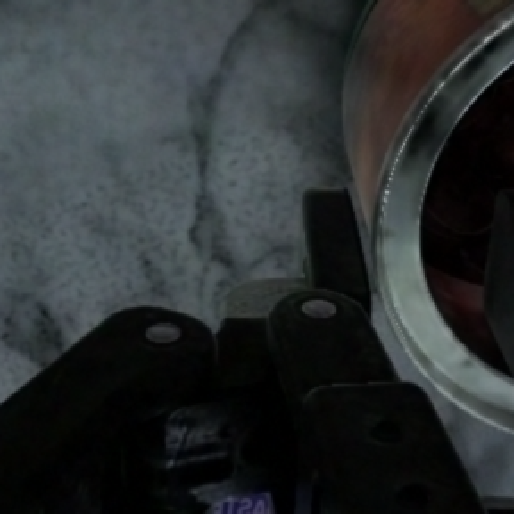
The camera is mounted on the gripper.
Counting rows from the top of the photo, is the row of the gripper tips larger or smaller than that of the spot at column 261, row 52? Larger
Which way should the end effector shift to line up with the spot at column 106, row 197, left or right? Left
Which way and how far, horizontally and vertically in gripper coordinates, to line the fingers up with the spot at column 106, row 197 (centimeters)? Left 5.7 centimeters and down 2.3 centimeters
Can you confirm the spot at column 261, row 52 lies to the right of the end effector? No
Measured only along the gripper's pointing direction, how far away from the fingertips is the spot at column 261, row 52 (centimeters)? 6.8 centimeters
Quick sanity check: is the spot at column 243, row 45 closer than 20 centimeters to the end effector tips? Yes
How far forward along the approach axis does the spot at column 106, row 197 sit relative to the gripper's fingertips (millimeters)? 69 millimeters
